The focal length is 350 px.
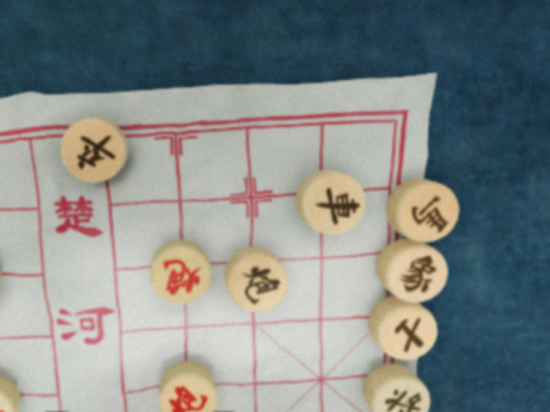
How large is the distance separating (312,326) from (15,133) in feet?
0.501

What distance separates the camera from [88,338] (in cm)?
14.4

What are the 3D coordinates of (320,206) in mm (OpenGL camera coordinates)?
(15, 1, -149)

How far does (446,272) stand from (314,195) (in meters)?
0.064

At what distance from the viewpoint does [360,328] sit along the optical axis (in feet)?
0.592

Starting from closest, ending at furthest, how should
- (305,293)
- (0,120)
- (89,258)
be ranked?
(0,120), (89,258), (305,293)

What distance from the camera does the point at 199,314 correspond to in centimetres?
15.7

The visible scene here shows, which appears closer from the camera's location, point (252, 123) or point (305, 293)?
point (252, 123)

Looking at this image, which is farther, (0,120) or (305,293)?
(305,293)

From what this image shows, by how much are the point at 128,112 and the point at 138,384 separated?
0.121 meters

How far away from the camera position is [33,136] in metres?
0.116

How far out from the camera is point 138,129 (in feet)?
0.423

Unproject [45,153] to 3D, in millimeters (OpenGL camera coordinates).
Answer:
(-91, 20, -119)

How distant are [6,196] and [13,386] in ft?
0.283

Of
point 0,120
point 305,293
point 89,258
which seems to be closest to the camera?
point 0,120

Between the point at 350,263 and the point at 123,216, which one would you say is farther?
the point at 350,263

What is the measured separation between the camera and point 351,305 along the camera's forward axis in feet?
0.578

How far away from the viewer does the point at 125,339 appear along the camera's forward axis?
0.149 meters

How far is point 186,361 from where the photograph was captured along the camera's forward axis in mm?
161

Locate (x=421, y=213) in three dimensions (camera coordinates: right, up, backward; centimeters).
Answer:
(5.4, -0.1, -16.2)

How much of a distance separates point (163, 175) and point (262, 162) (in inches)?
1.63

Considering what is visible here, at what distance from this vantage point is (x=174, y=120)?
0.132 metres

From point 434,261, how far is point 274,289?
6.6 cm
